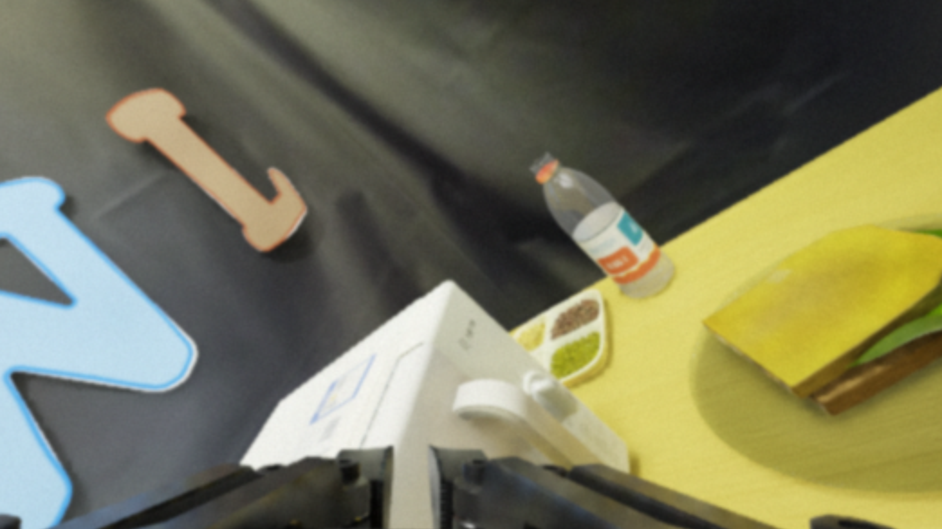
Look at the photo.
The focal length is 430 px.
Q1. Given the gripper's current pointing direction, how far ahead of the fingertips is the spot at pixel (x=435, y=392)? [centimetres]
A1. The forward offset of the spot at pixel (x=435, y=392) from the gripper's fingertips along the gripper's pointing direction is 11.6 centimetres.

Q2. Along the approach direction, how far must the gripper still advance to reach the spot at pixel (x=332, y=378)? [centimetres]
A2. The approach depth from the fingertips to the spot at pixel (x=332, y=378) is about 25.4 centimetres.

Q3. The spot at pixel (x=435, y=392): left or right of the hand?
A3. From the hand's current position, the spot at pixel (x=435, y=392) is to the right.

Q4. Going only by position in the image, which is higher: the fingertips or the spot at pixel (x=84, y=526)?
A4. In the image, the fingertips appear higher than the spot at pixel (x=84, y=526).

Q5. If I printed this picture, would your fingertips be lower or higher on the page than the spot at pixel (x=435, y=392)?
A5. The fingertips are lower in the picture.

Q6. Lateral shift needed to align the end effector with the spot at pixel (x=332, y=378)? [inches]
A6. The off-center distance of the spot at pixel (x=332, y=378) from the gripper centerline is 2.8 inches left.

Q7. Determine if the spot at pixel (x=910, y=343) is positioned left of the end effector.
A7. no

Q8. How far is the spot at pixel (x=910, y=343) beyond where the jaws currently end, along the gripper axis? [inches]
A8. To be level with the spot at pixel (x=910, y=343), the gripper must still advance 5.2 inches.

